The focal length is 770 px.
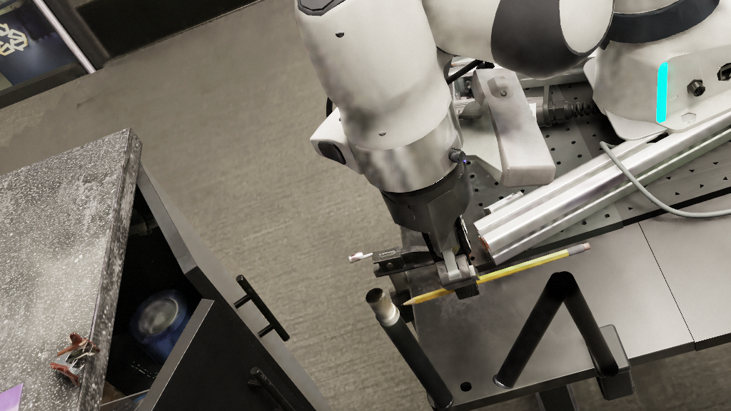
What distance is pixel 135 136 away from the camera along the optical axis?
117.3cm

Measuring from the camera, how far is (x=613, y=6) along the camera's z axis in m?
0.53

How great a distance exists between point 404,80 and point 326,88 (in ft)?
0.19

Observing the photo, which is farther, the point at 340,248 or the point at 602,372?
the point at 340,248

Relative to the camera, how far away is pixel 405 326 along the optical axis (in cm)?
56.3

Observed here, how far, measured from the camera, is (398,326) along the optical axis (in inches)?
21.86

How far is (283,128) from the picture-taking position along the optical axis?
8.339ft

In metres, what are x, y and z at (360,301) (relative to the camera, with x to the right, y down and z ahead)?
(-0.012, 0.241, 1.927)

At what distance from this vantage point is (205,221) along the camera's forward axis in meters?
2.36

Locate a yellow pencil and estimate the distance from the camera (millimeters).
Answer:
(485,277), 738 millimeters

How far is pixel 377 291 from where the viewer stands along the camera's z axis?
0.54 meters

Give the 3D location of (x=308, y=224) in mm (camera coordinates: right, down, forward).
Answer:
(-163, 54, 2188)

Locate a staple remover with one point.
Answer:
[71,354]

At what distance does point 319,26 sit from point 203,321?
1.612 ft

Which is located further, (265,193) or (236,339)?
(265,193)

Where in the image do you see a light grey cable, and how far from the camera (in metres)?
(607, 145), 0.864 metres

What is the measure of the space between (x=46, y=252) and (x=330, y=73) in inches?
25.80

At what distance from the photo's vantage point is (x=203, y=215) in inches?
93.85

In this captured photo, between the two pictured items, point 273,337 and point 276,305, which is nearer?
point 273,337

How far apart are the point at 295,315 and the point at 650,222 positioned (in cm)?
127.9
